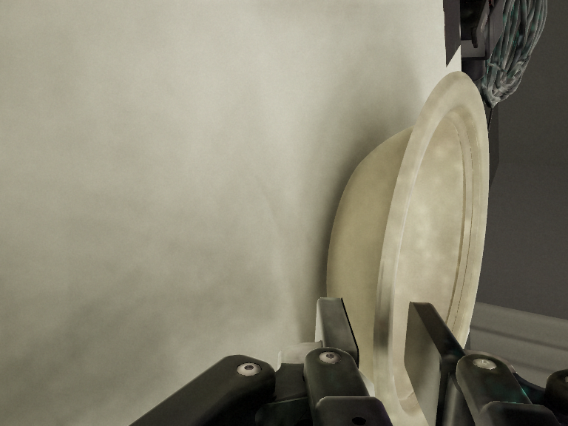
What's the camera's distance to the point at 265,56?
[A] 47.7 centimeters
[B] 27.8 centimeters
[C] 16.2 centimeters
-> [C]
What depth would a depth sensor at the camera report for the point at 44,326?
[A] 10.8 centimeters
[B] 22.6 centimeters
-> [A]
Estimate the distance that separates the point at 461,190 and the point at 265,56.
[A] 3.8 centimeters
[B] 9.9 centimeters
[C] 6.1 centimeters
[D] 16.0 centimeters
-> [D]
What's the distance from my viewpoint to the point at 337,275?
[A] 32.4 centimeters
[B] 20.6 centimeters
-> [B]
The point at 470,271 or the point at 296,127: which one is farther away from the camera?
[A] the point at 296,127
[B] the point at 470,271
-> [B]
